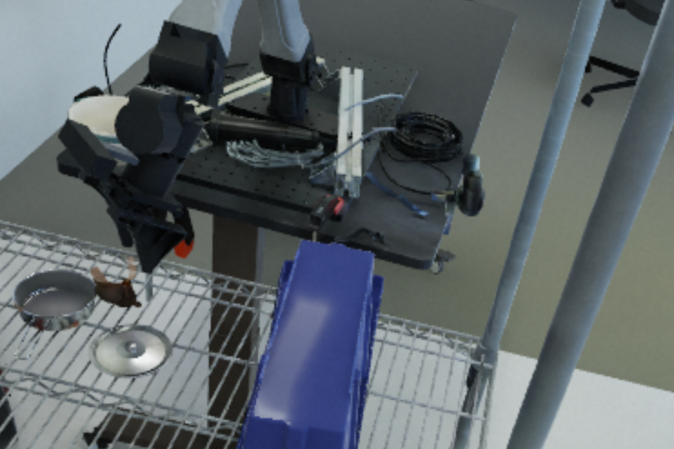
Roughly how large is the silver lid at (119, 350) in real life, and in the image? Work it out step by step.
Actual size ≈ 9.8 cm
Edge pixels: (89, 350), (172, 350)
Size in pixels = 172 - 89 = 83 px
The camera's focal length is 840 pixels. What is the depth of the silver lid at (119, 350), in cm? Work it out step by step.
Distance = focal length * actual size / size in pixels = 840 * 9.8 / 83 = 99.2 cm
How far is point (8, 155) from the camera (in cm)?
246.9
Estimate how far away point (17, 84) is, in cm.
242.6
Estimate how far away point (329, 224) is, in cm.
129.7
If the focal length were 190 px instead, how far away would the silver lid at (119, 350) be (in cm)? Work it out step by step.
Distance = focal length * actual size / size in pixels = 190 * 9.8 / 83 = 22.4 cm
